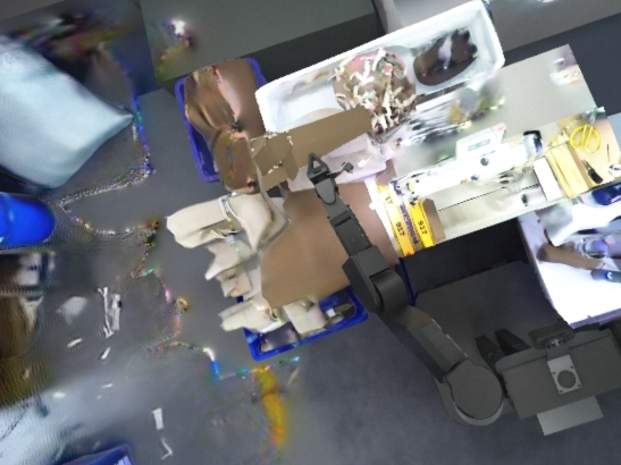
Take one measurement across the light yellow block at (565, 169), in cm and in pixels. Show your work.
Actual size: about 18.1 cm
Edges: (554, 148), (578, 194)
Size in pixels = sqrt((578 - 554)^2 + (194 - 148)^2) = 52 px
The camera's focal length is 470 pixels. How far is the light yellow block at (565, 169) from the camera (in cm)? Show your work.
Depth = focal length * actual size / size in pixels = 470 * 18.1 / 52 = 163.6 cm
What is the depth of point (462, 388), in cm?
111.9
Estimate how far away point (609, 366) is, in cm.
107.6
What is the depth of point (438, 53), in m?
1.942
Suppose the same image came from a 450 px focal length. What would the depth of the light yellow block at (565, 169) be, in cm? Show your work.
Depth = focal length * actual size / size in pixels = 450 * 18.1 / 52 = 156.6 cm
